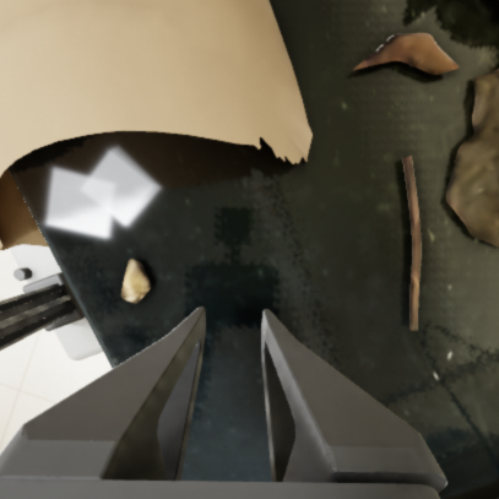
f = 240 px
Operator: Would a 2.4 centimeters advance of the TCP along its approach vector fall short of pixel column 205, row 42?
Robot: yes
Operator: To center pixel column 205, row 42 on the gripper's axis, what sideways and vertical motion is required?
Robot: 1.0 centimeters to the left, then 11.0 centimeters up
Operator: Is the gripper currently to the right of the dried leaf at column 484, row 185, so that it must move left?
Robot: no
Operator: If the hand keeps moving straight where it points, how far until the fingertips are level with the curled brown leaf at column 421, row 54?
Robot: 7.2 centimeters
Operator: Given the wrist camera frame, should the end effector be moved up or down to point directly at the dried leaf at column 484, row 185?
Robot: up
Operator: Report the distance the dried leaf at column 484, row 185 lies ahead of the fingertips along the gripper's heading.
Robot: 5.0 centimeters
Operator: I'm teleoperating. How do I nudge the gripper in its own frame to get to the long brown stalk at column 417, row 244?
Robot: 10.7 centimeters to the right, then 2.2 centimeters up, then 4.0 centimeters forward
